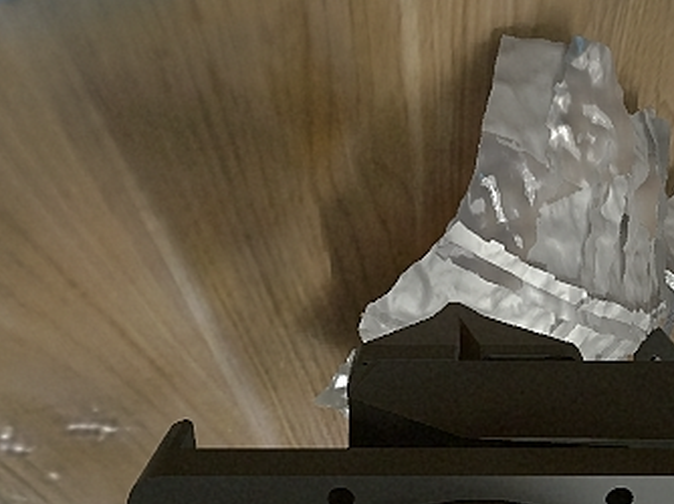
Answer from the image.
lateral delta fingertips to the crumpled sheet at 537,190
Give it in m. Just the number. Count left as positive.
Answer: -0.03
gripper has to go left to reach the surface at 511,111?
Answer: no
pointing at the surface at 35,402: required horizontal and vertical move
Give it in m. Just the number. Use signs: + is left and up.
Answer: 0.16, -0.06
Project the fingertip-to-surface at 35,402 vector onto the approach axis: how long is it in m? Just the number.
Answer: 0.03
